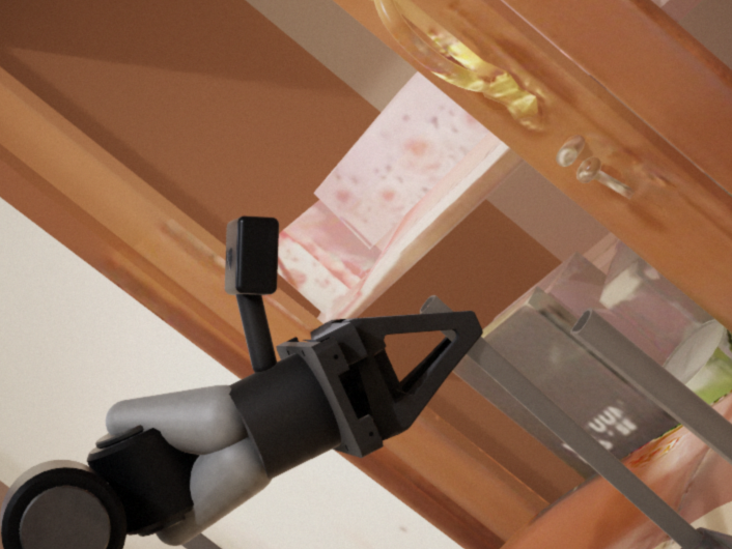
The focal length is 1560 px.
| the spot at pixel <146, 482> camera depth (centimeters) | 83.9 |
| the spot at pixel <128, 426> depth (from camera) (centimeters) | 85.1 |
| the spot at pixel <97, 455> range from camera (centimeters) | 84.6 |
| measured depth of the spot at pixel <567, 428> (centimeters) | 89.3 |
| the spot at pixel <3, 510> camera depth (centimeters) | 81.3 |
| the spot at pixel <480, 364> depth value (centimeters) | 88.3 |
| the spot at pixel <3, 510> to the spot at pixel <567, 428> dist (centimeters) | 31.7 |
